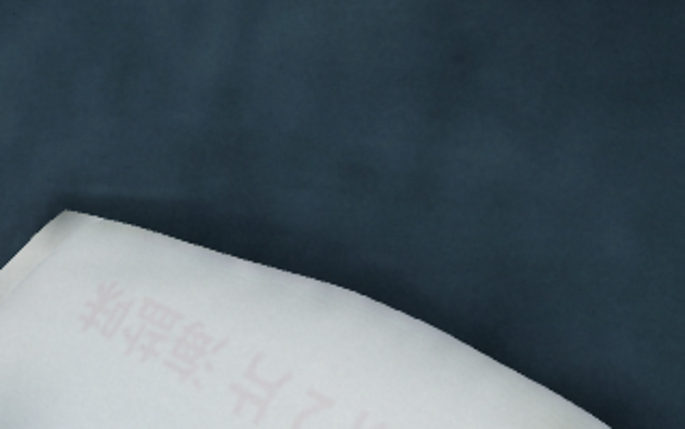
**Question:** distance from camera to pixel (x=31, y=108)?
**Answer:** 35.7 centimeters

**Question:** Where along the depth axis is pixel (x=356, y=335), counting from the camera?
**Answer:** 28.3 centimeters

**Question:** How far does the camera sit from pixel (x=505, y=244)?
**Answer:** 31.7 centimeters

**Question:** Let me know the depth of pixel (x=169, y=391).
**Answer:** 28.2 centimeters

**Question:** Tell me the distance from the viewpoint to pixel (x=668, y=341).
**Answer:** 30.2 centimeters

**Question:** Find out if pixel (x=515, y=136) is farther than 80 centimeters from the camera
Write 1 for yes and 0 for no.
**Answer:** 0

